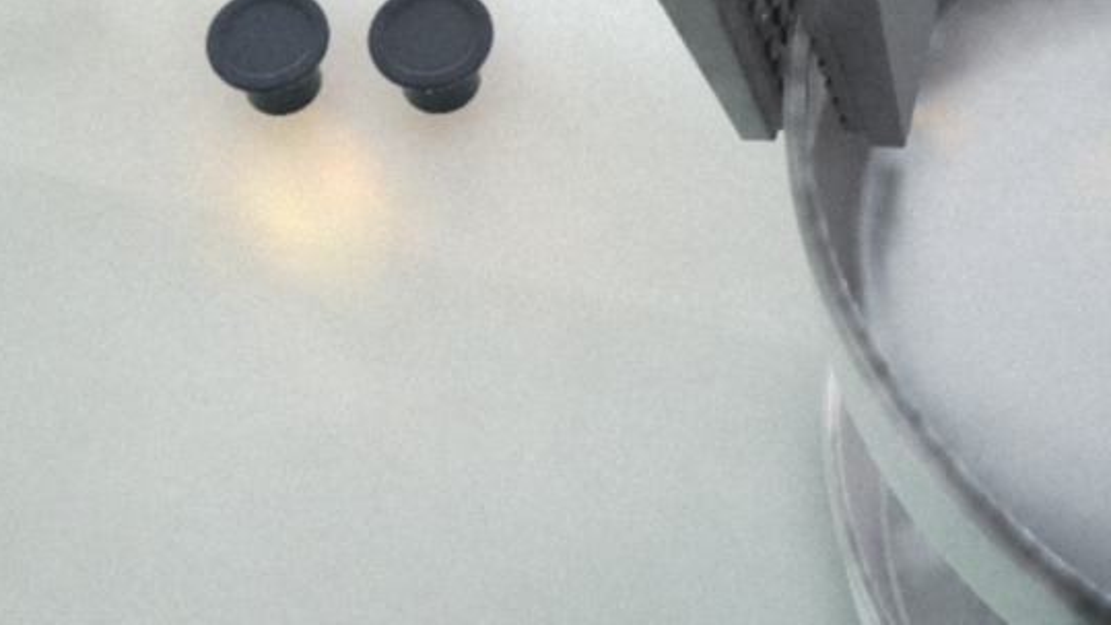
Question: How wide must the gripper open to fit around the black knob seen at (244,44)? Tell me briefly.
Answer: Approximately 25 millimetres.

